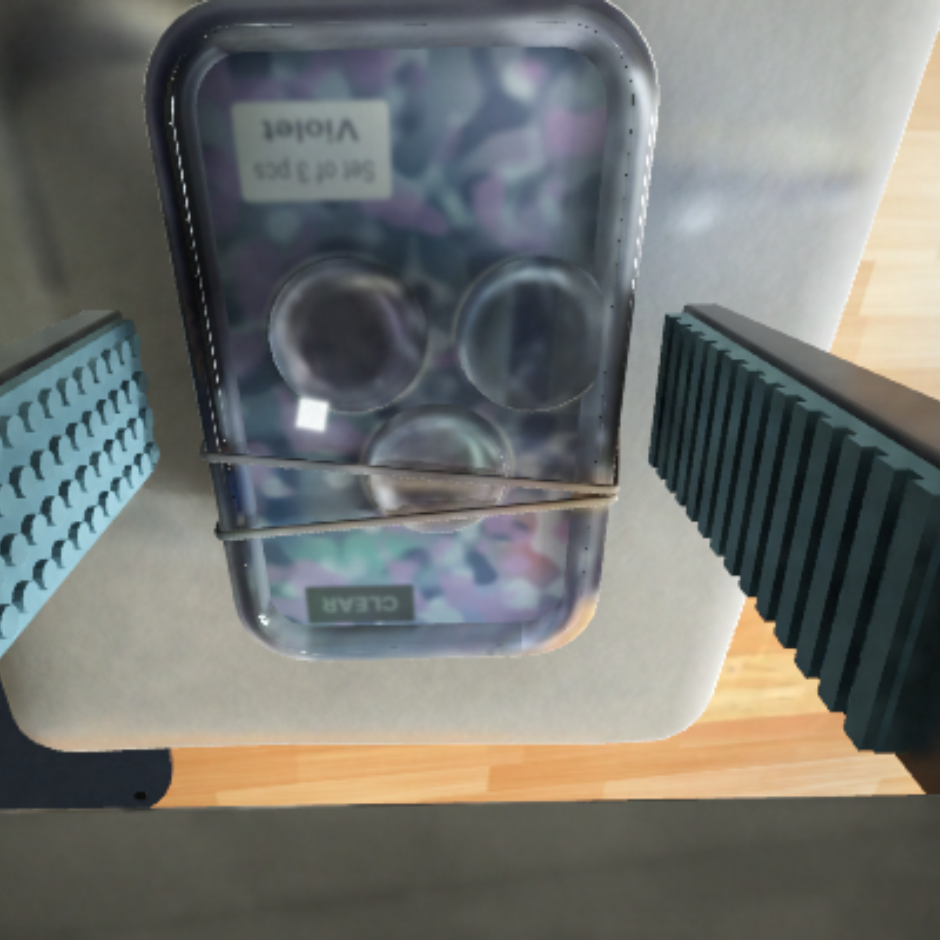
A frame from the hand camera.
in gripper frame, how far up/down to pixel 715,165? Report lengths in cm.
It's 3 cm up in the gripper's frame.
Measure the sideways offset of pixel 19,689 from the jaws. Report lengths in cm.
Probably 10 cm left.
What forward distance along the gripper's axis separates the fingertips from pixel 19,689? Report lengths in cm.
5 cm in the pointing direction.
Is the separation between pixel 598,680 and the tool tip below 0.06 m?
No
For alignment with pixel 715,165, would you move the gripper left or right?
It's right for pixel 715,165.
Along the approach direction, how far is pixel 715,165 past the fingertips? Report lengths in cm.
Estimated 3 cm.
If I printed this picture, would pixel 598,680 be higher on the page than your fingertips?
No.
